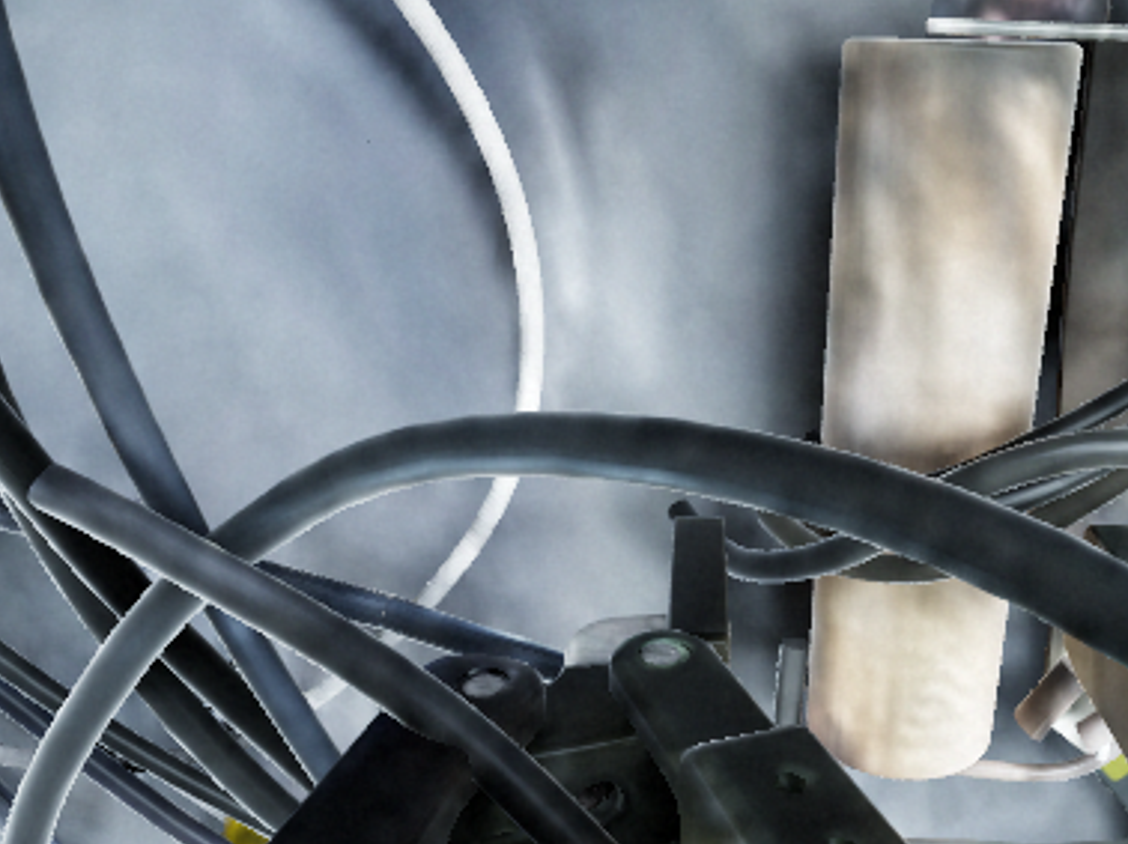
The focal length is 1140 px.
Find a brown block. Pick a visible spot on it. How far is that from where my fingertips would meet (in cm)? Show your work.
Where the fingertips would meet: pixel (893, 567), depth ≈ 17.0 cm
Brown block: pixel (947, 132), depth ≈ 15.3 cm
Forward = object depth - fingertip depth = 15.3 - 17.0 = -1.7 cm
Right of the fingertips ≈ 0.5 cm
Down from the fingertips ≈ -5.8 cm
Straight-line distance = sqrt(forward^2 + right^2 + down^2) = sqrt((-1.7)^2 + 0.5^2 + (-5.8)^2) = 6.1 cm
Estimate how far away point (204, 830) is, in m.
0.223
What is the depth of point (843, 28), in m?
0.177
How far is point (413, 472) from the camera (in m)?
0.104
